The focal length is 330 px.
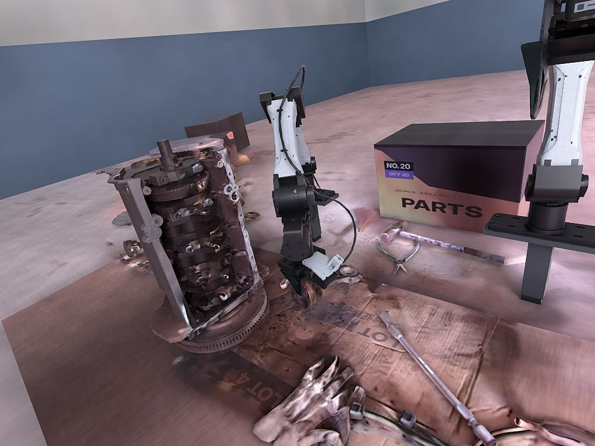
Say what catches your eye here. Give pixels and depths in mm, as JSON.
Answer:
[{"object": "grey socket extension bar", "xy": [468, 414], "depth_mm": 516}, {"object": "engine block", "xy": [193, 276], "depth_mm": 748}, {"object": "hammer", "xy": [399, 226], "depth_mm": 1103}, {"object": "dirty white work glove", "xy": [278, 420], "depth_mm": 563}]

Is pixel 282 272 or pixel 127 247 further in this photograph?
pixel 127 247

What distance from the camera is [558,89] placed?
570 mm

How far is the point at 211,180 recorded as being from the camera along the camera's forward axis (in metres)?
0.778

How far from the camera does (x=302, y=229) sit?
0.657m

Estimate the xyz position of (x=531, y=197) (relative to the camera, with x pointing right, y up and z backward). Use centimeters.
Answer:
(45.7, 4.9, -63.8)

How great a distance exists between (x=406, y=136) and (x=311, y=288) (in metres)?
0.683

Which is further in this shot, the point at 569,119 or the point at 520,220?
the point at 520,220

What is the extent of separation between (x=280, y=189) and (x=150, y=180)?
265 millimetres

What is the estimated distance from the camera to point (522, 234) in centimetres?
68.4

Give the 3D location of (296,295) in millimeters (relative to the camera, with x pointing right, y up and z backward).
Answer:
(-2, -182, -817)

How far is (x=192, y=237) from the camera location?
73.3 centimetres

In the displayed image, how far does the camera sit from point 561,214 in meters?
0.637

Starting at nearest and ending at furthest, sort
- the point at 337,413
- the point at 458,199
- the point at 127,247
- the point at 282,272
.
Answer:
the point at 337,413, the point at 282,272, the point at 458,199, the point at 127,247

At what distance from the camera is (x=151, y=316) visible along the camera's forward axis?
2.612ft

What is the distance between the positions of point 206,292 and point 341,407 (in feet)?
1.331

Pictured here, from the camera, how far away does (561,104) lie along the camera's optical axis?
571mm

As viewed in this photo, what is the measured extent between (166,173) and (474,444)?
0.698 metres
